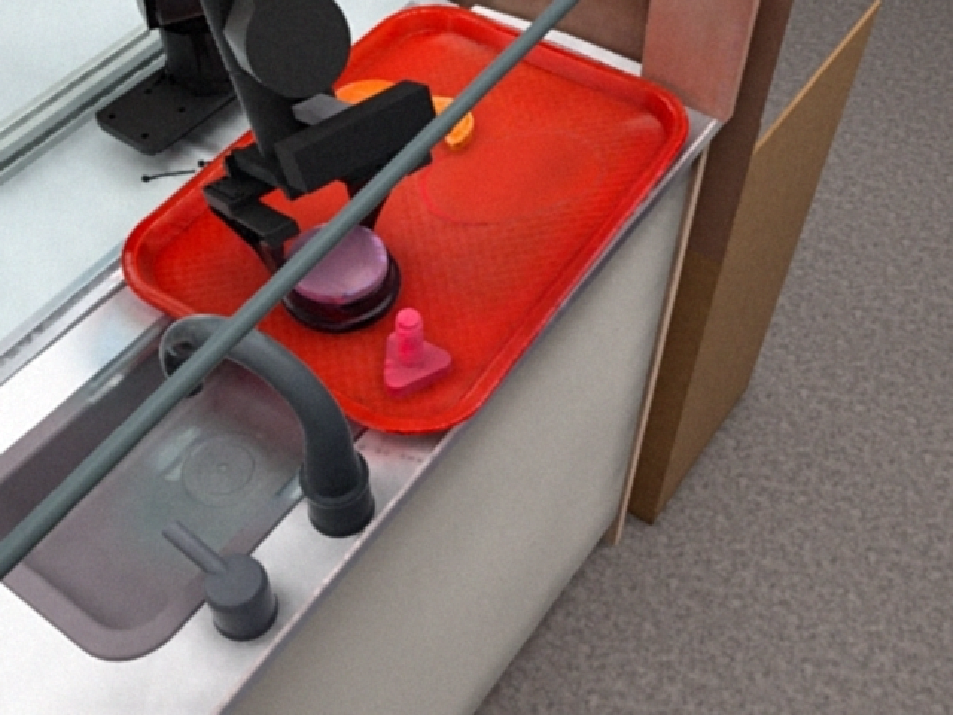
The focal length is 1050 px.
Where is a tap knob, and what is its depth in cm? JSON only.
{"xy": [230, 601], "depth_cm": 57.6}
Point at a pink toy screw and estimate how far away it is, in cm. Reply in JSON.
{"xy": [402, 346], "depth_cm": 68.7}
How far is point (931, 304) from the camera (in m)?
1.74
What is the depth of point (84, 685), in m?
0.59
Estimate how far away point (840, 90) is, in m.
1.14
